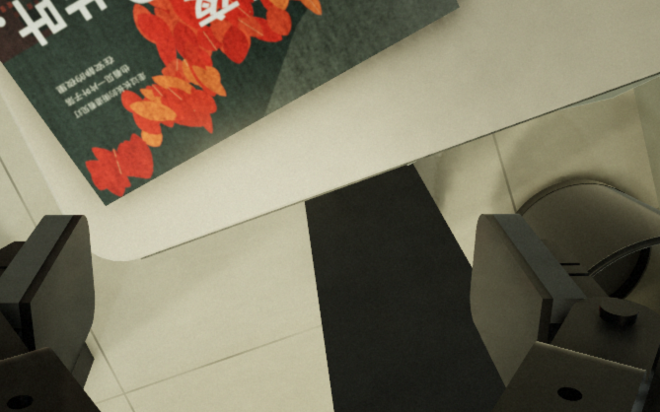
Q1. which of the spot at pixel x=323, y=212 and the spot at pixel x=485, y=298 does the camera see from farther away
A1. My answer is the spot at pixel x=323, y=212.

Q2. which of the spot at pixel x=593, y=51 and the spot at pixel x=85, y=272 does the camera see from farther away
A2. My answer is the spot at pixel x=593, y=51.

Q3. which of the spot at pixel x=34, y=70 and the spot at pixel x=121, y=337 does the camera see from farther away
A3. My answer is the spot at pixel x=121, y=337.

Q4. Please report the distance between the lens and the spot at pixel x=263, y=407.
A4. The depth is 118.9 cm.

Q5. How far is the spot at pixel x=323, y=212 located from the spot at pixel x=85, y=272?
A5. approx 80.8 cm

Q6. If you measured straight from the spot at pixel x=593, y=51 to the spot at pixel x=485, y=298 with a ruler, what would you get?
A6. Roughly 18.4 cm in a straight line.

